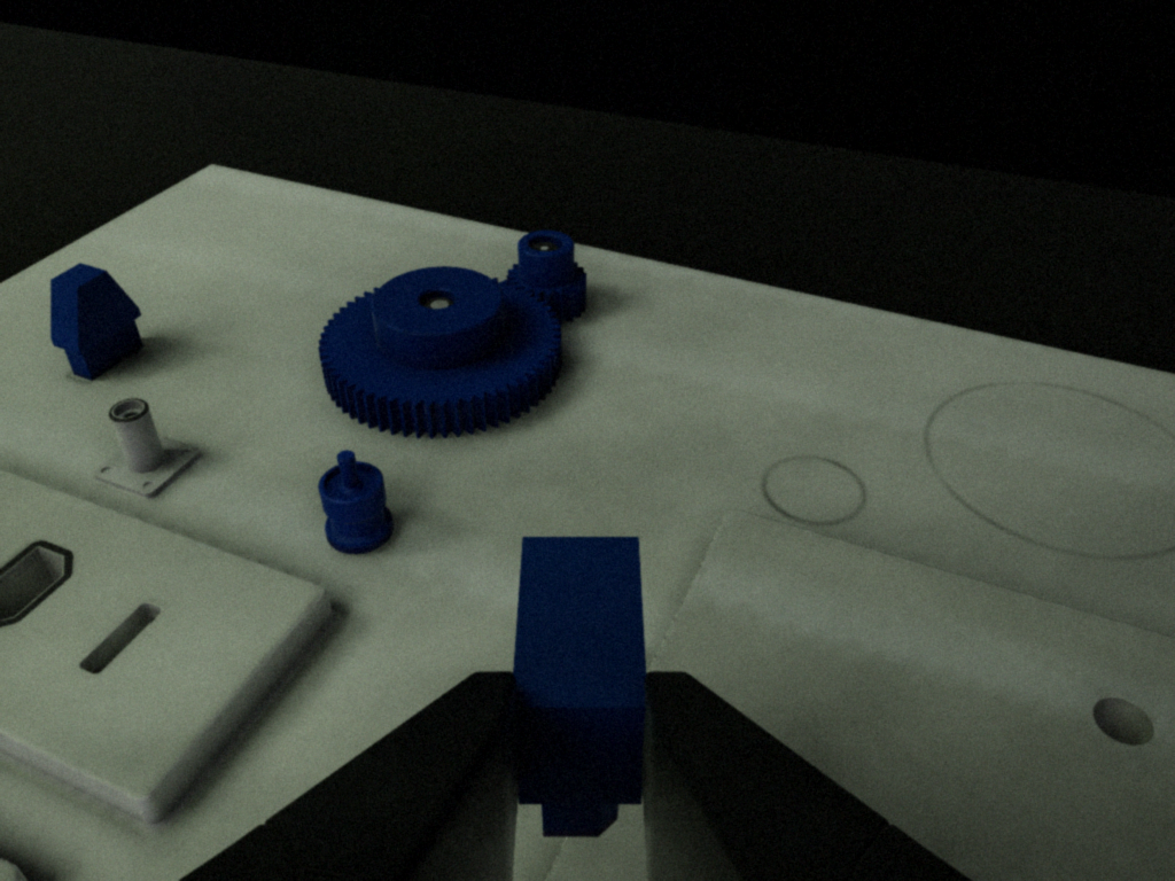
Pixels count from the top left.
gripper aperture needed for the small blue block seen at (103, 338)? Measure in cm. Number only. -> 2.2
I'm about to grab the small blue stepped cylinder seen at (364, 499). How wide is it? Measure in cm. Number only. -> 1.3
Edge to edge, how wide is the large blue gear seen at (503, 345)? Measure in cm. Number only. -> 6.0
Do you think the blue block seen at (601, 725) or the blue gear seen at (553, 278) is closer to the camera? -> blue block
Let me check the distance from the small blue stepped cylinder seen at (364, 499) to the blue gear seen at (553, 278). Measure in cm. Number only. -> 9.8
